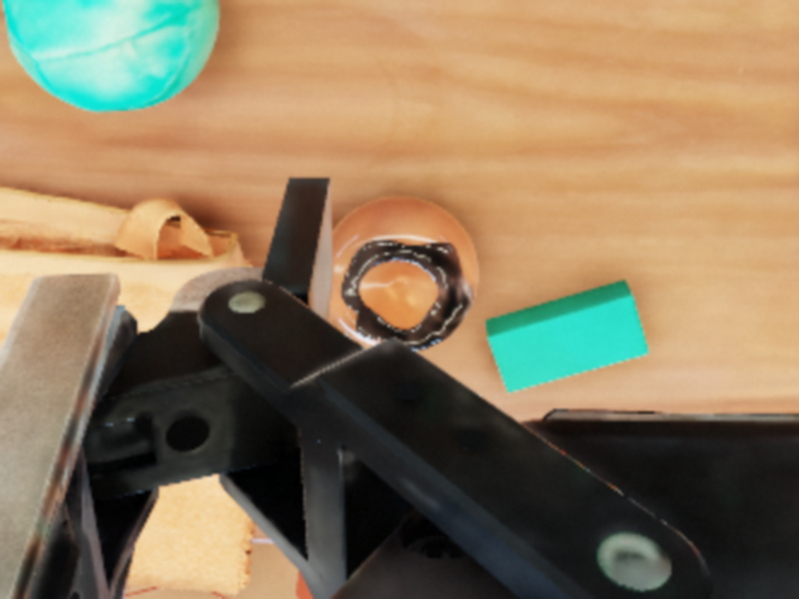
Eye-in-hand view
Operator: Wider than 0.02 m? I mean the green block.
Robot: Yes.
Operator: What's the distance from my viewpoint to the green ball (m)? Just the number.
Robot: 0.270
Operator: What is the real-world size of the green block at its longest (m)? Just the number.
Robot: 0.060
